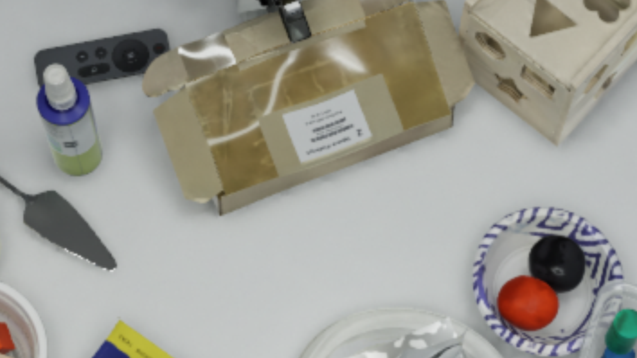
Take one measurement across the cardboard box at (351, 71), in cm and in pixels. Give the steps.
True size ≈ 31.3 cm
Endpoints: (165, 144), (455, 32)
Apparent size = √((455 - 165)² + (144 - 32)²) = 311 px
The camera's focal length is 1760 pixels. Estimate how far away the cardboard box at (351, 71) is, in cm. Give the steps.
Distance = focal length · true size / apparent size = 1760 · 31.3 / 311 = 177.1 cm
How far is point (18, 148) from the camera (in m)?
1.812
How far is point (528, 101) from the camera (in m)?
1.783
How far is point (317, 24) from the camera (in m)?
1.746
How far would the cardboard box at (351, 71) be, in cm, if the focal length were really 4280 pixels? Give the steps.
Distance = focal length · true size / apparent size = 4280 · 31.3 / 311 = 430.8 cm
